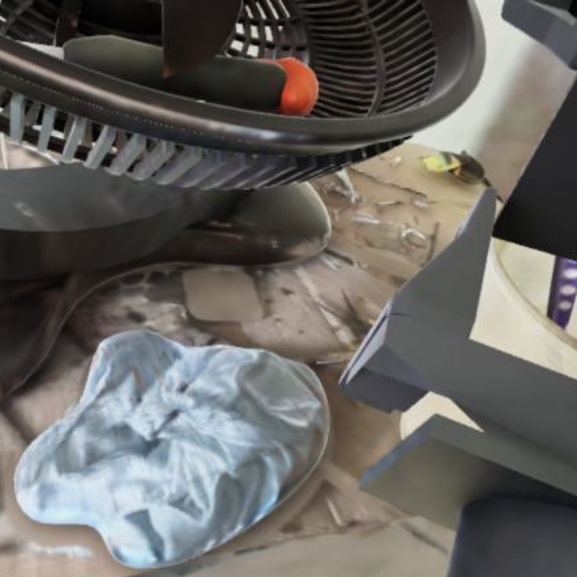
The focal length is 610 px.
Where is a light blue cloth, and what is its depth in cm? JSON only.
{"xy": [155, 491], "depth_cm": 33.3}
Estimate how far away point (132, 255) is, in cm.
48.2
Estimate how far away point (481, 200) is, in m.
0.193
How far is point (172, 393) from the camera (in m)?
0.381
